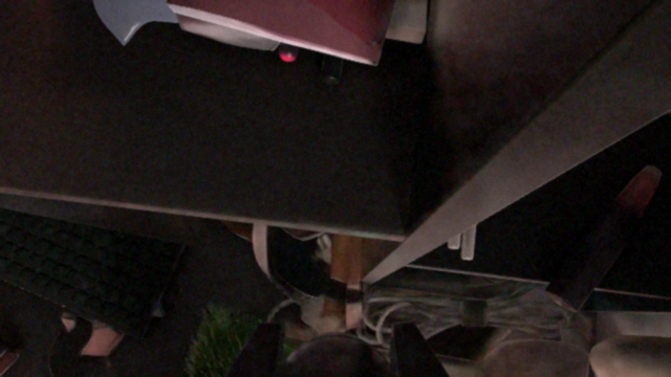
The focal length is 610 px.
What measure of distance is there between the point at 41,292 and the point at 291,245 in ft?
0.973

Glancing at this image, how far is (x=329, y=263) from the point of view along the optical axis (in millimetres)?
713

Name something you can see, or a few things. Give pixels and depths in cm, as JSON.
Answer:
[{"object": "white power cord", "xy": [475, 313], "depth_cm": 66.5}, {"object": "red-tipped tube", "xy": [578, 282], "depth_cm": 37.7}]

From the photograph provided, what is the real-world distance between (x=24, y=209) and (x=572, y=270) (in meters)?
0.551

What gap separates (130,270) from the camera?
71.1 cm

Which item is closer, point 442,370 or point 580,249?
point 442,370

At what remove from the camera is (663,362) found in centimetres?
46.0

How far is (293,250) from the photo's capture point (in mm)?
710

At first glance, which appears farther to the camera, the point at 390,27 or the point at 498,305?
the point at 498,305

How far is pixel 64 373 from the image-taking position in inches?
27.59

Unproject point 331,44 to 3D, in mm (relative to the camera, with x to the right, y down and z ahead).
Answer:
(-1, -56, 236)

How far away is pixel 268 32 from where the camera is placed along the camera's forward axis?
23.5 cm

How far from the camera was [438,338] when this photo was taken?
68.6cm

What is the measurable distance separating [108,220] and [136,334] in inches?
6.23

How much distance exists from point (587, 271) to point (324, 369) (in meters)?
0.351

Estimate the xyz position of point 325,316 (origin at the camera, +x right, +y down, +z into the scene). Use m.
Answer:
(-0.011, 0.146, 0.697)

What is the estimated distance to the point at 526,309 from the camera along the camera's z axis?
69.3 cm

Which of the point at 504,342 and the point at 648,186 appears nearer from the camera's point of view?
the point at 648,186
